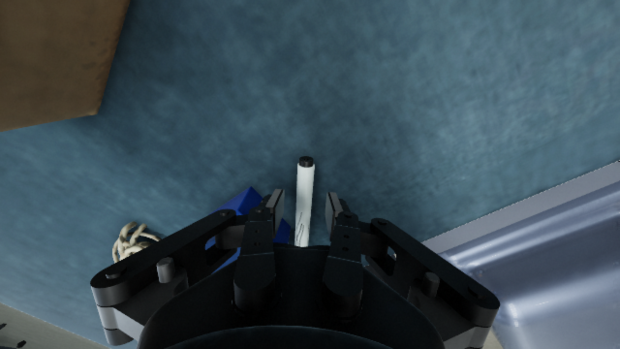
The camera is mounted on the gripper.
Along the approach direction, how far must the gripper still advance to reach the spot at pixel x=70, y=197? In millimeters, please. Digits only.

49

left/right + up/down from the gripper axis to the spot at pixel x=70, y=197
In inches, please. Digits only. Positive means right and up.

(-9.9, -0.6)

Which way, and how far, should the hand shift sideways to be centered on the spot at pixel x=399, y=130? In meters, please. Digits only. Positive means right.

+0.080

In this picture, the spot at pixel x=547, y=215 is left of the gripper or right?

right

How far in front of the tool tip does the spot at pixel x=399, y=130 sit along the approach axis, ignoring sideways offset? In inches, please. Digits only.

1.1

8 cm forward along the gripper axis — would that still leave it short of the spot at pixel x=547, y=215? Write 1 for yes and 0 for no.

1

